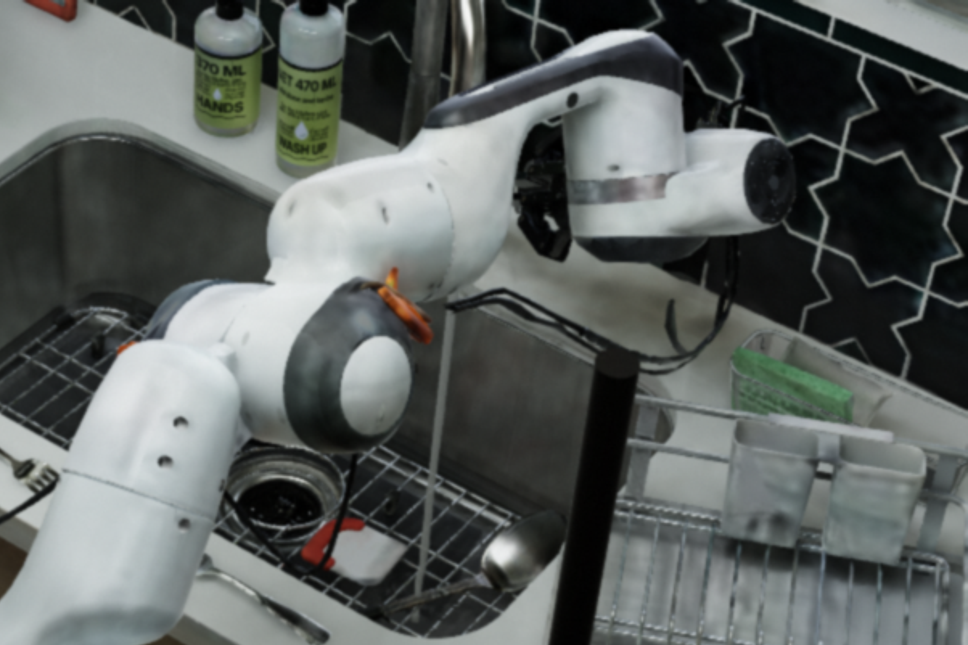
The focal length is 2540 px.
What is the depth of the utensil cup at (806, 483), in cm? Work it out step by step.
True size ≈ 15.4 cm
Opposite edges: (727, 471), (916, 502)
Size in pixels = √((916 - 727)² + (502 - 471)²) = 192 px
Depth = focal length · true size / size in pixels = 2540 · 15.4 / 192 = 203.7 cm
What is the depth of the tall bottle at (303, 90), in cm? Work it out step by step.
True size ≈ 6.0 cm
Opposite edges: (278, 89), (340, 92)
Size in pixels = √((340 - 278)² + (92 - 89)²) = 62 px
Depth = focal length · true size / size in pixels = 2540 · 6.0 / 62 = 245.8 cm
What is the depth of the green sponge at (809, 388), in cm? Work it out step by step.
True size ≈ 11.6 cm
Opposite edges: (731, 354), (853, 408)
Size in pixels = √((853 - 731)² + (408 - 354)²) = 133 px
Depth = focal length · true size / size in pixels = 2540 · 11.6 / 133 = 221.5 cm
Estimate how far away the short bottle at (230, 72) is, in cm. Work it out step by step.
True size ≈ 6.7 cm
Opposite edges: (194, 71), (261, 73)
Size in pixels = √((261 - 194)² + (73 - 71)²) = 67 px
Depth = focal length · true size / size in pixels = 2540 · 6.7 / 67 = 254.0 cm
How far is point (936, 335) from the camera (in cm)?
228.5
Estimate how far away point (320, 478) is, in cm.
257.3
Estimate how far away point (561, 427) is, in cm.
242.3
